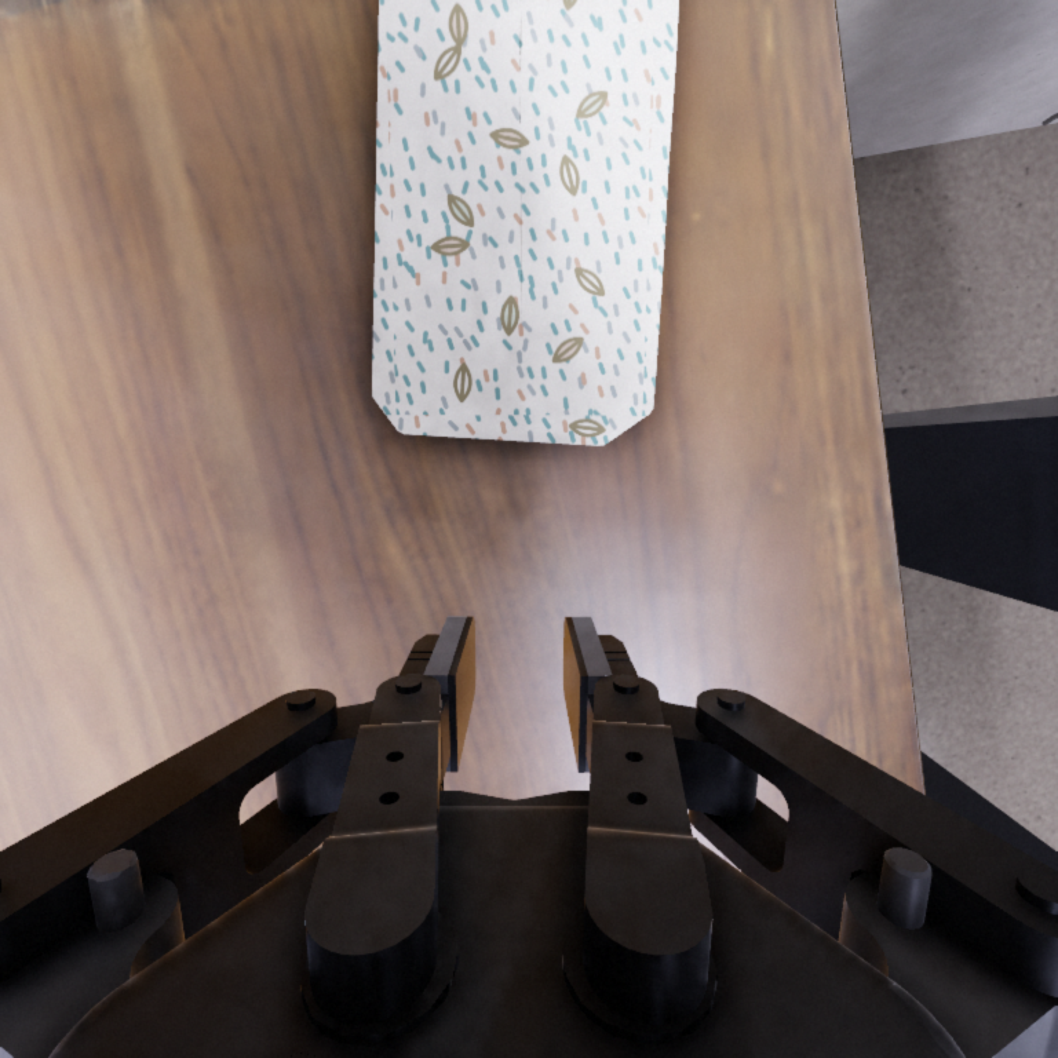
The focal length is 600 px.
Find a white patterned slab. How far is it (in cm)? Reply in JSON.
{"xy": [515, 351], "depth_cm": 19.0}
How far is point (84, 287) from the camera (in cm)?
19.8
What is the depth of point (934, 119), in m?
0.92
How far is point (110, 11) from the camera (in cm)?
18.8
